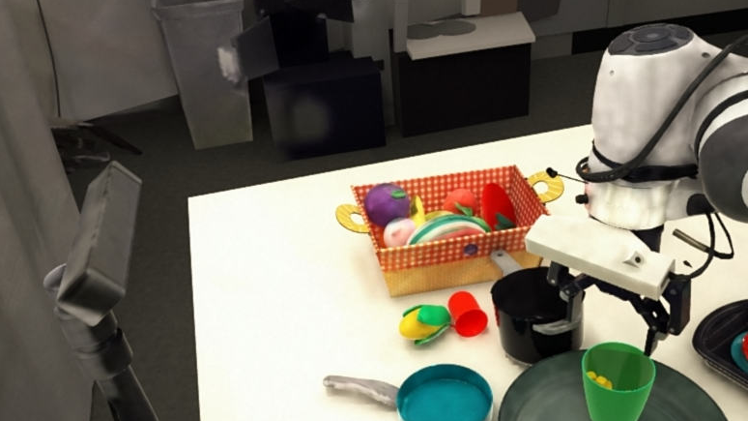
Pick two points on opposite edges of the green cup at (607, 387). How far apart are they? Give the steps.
Actual size ≈ 6.9 cm
Edges: (584, 387), (651, 387)
Size in pixels = 651 - 584 = 67 px
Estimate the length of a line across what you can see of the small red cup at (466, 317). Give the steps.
Actual size ≈ 6.2 cm
Edges: (451, 296), (478, 334)
Size in pixels = sqrt((478 - 451)^2 + (334 - 296)^2) = 47 px
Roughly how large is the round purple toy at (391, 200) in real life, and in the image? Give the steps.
Actual size ≈ 6.7 cm
Edges: (366, 213), (406, 193)
Size in pixels = sqrt((406 - 366)^2 + (213 - 193)^2) = 45 px
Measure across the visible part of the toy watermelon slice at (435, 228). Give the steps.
Actual size ≈ 9.4 cm
Edges: (412, 232), (478, 222)
Size in pixels = sqrt((478 - 412)^2 + (232 - 222)^2) = 67 px
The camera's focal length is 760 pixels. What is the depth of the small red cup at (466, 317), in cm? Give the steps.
Distance = focal length * actual size / size in pixels = 760 * 6.2 / 47 = 100.3 cm
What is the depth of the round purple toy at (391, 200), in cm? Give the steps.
Distance = focal length * actual size / size in pixels = 760 * 6.7 / 45 = 113.2 cm
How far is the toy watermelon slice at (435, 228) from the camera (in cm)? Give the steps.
Distance = focal length * actual size / size in pixels = 760 * 9.4 / 67 = 106.6 cm
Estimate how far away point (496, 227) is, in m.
1.10
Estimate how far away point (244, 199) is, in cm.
136.2
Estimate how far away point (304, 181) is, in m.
1.41
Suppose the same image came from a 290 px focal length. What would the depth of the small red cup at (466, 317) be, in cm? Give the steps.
Distance = focal length * actual size / size in pixels = 290 * 6.2 / 47 = 38.3 cm
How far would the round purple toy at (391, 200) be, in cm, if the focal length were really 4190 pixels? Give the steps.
Distance = focal length * actual size / size in pixels = 4190 * 6.7 / 45 = 623.8 cm
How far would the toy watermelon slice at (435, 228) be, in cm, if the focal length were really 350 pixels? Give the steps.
Distance = focal length * actual size / size in pixels = 350 * 9.4 / 67 = 49.1 cm
